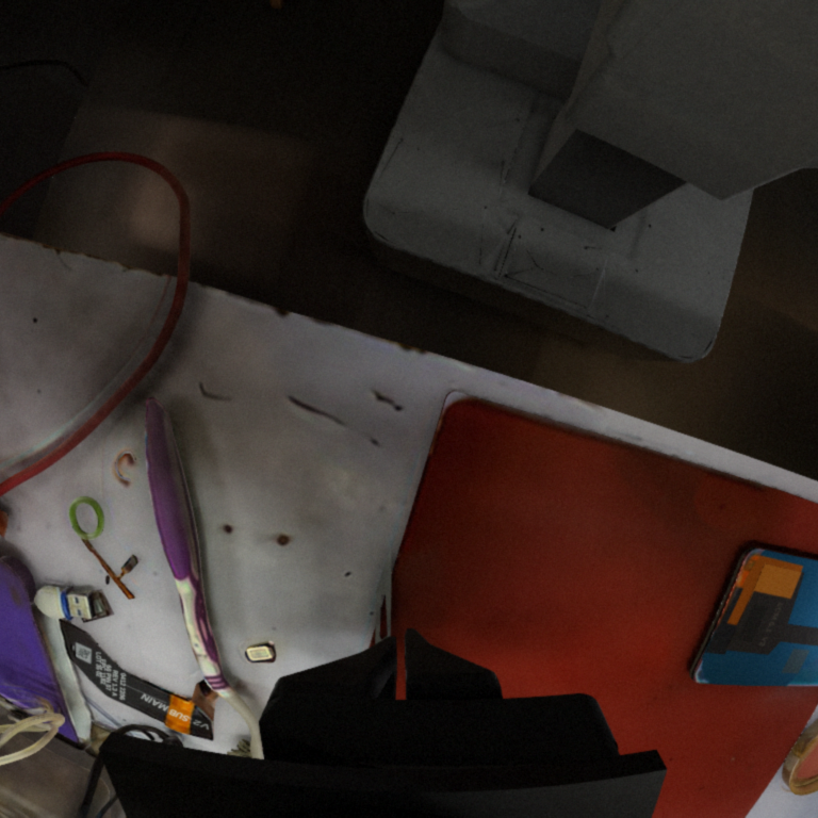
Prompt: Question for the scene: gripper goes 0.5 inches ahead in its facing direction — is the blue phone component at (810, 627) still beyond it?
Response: Yes

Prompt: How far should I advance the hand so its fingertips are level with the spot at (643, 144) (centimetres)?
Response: ~22.7 centimetres

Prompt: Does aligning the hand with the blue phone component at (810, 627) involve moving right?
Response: Yes

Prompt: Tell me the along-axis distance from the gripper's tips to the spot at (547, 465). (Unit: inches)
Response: ~0.9 inches

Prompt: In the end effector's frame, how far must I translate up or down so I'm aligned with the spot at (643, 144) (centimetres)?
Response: Up 27.2 centimetres

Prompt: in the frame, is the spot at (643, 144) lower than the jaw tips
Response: No

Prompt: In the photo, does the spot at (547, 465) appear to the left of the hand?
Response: No

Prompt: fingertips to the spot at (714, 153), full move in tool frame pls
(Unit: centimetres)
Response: Right 22.3 centimetres, up 25.7 centimetres, forward 19.0 centimetres

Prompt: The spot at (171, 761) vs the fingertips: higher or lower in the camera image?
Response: Lower

